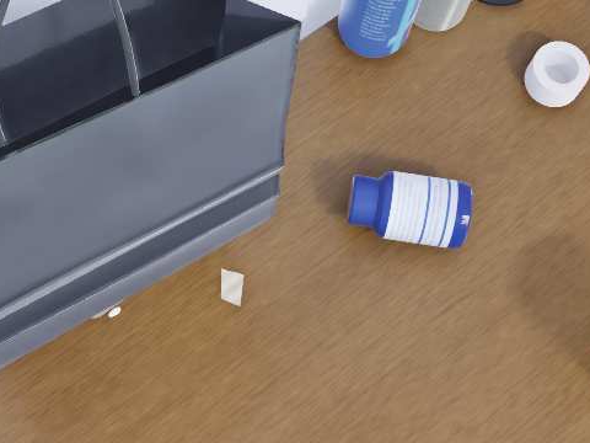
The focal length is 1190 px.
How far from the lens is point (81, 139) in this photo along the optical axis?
589 mm

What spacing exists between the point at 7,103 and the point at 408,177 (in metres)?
0.403

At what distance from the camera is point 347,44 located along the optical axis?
1.081 metres

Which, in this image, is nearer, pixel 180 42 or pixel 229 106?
pixel 229 106

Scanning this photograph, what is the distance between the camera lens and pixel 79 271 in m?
0.756

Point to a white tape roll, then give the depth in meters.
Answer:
[559,85], 1.063 meters

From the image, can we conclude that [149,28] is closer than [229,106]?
No

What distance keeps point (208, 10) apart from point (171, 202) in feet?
0.392

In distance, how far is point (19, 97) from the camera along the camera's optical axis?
0.695 m

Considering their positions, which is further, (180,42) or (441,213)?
(441,213)

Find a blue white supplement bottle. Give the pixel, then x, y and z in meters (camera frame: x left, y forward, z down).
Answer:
(449, 213), at (-0.128, 0.986, -0.007)

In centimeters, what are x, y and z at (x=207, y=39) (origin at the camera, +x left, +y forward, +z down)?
(5.8, 78.1, -11.9)

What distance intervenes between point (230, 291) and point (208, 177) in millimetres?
286

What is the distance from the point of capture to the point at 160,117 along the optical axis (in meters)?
0.613

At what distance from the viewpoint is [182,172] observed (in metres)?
0.704

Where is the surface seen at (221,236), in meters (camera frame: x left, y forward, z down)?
(0.053, 0.868, 0.011)

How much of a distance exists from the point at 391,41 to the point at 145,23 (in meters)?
0.408

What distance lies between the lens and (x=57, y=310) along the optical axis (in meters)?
0.802

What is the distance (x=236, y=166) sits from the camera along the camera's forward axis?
745 mm
